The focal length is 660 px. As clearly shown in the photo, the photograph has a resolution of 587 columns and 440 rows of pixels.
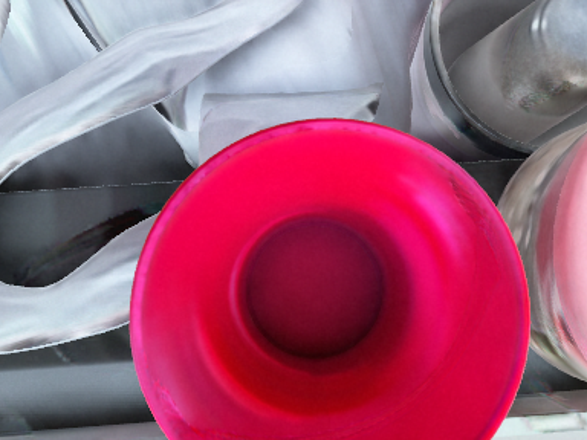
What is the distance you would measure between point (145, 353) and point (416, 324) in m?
0.077

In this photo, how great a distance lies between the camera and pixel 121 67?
20.3 cm

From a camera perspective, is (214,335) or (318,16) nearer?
(214,335)

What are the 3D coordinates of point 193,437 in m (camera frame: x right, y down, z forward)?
(-0.018, 0.040, 0.121)

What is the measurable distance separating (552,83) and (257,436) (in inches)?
7.45

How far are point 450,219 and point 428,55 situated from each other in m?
0.131

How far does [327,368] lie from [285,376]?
1.8 cm

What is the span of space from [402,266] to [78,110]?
10.6 cm

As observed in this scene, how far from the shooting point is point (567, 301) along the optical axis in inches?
5.50

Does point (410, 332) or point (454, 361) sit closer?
point (454, 361)

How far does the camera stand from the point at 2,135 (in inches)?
7.99

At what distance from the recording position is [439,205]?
0.136 metres

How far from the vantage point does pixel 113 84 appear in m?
0.201

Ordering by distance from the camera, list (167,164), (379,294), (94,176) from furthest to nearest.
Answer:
(167,164), (94,176), (379,294)

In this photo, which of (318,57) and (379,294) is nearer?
(379,294)

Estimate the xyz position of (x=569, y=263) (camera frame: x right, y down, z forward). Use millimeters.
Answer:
(57, 9, 136)

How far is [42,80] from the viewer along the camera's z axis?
0.854 feet

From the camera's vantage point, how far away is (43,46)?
0.256m

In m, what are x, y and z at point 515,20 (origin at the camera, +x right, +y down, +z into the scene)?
(0.091, -0.082, 0.271)

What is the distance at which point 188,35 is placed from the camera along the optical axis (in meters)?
0.211

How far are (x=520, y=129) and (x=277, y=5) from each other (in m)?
0.135

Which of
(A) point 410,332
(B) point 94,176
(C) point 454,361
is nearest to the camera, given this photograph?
(C) point 454,361

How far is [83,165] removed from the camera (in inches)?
11.50
